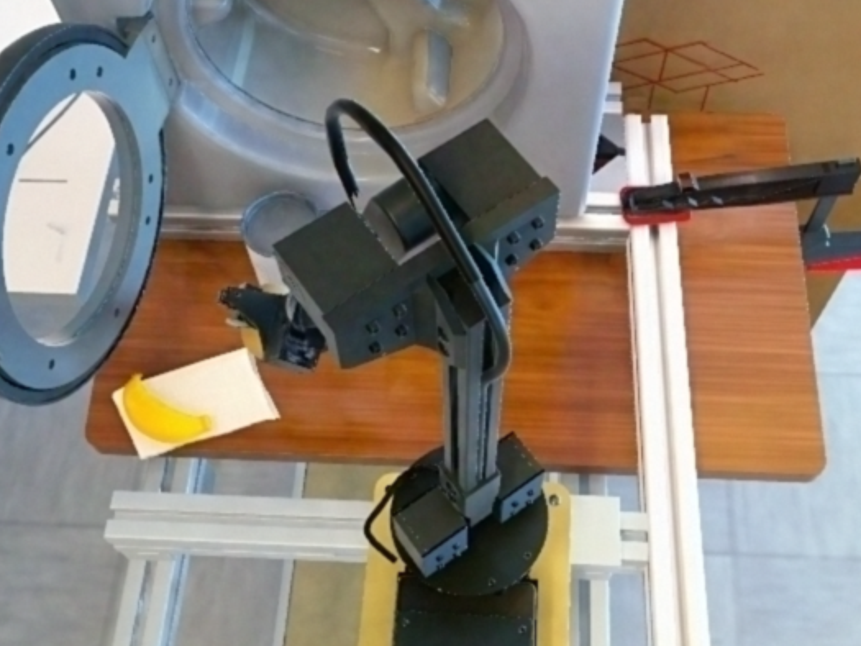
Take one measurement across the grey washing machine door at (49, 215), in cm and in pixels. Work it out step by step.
True span ≈ 24.6 cm
Opposite edges: (40, 406), (60, 23)
Apparent span = √((60 - 40)² + (406 - 23)²) = 384 px
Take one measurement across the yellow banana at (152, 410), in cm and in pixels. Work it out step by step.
True span ≈ 7.0 cm
Opposite edges: (123, 392), (196, 437)
Apparent span = √((196 - 123)² + (437 - 392)²) = 86 px
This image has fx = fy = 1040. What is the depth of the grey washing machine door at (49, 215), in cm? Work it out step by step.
Distance from the camera = focal length × true span / apparent span = 1040 × 24.6 / 384 = 66.6 cm
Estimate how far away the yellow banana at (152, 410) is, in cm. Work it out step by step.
Distance from the camera = focal length × true span / apparent span = 1040 × 7.0 / 86 = 84.7 cm
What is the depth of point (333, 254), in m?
0.389
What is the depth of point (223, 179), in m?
0.865
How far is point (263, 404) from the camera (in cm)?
85.6
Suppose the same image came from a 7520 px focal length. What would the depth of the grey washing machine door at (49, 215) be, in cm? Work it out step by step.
Distance from the camera = focal length × true span / apparent span = 7520 × 24.6 / 384 = 481.8 cm
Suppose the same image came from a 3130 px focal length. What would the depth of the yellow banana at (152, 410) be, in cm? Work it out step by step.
Distance from the camera = focal length × true span / apparent span = 3130 × 7.0 / 86 = 254.8 cm
